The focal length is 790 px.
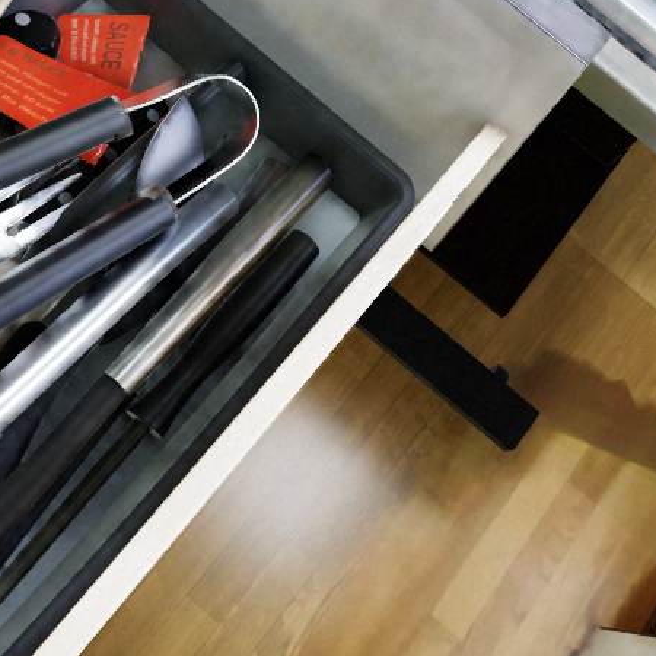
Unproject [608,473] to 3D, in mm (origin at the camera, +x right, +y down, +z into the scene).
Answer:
(432, 223, 1207)

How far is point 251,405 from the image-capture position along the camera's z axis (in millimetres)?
300

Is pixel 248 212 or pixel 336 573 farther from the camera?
pixel 336 573

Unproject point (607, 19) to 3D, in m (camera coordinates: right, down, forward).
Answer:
(0.167, -0.184, 0.474)

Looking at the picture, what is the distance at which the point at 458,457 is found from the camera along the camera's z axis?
46.06 inches

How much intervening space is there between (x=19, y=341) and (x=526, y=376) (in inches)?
38.82

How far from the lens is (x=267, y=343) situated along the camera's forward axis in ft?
1.23

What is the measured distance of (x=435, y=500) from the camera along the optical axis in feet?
3.76

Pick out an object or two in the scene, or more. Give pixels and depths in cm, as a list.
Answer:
- black handled utensil (185,376): 37.0 cm

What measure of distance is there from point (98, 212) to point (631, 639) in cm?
95.3

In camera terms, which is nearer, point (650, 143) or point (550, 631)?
point (650, 143)

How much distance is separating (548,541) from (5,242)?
3.274 feet

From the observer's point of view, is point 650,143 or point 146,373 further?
point 650,143

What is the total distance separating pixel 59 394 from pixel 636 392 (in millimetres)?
1087

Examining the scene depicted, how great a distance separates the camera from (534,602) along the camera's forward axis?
3.709 ft

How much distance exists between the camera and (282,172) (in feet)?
1.36

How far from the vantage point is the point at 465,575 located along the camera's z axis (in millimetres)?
1123

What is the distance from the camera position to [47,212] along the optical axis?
0.37m
